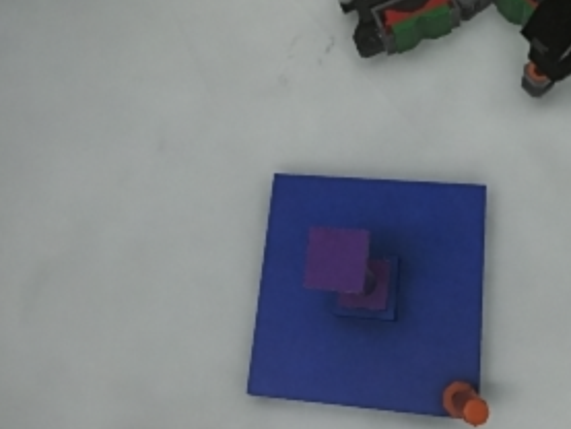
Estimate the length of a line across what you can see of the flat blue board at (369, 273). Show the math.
Actual size ≈ 14.5 cm
Edge pixels: (362, 408), (375, 179)
Size in the image = sqrt((375 - 362)^2 + (408 - 179)^2) = 229 px
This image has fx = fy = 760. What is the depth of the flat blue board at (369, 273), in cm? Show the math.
Distance = focal length * actual size / size in the image = 760 * 14.5 / 229 = 48.1 cm
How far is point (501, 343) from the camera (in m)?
0.480
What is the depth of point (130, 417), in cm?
50.4
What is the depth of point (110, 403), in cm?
50.9
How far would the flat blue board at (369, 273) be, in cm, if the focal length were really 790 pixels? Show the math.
Distance = focal length * actual size / size in the image = 790 * 14.5 / 229 = 50.0 cm
